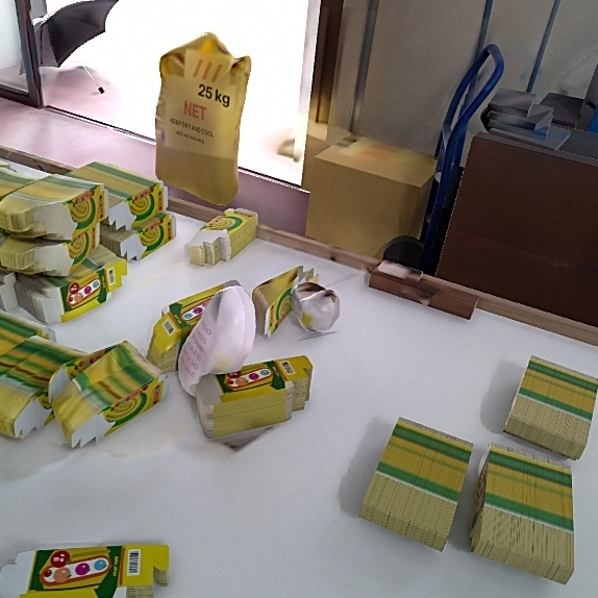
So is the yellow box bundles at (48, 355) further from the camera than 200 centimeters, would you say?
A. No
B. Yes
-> A
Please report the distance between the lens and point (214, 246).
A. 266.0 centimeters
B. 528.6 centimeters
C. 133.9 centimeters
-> C
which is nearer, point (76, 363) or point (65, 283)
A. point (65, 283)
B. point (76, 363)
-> B
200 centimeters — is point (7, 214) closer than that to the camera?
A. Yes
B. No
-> A
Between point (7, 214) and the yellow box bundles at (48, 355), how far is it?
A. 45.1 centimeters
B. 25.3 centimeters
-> B
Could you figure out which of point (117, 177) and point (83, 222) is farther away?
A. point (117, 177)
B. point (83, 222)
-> A
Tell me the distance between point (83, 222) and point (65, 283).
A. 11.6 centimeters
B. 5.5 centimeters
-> A
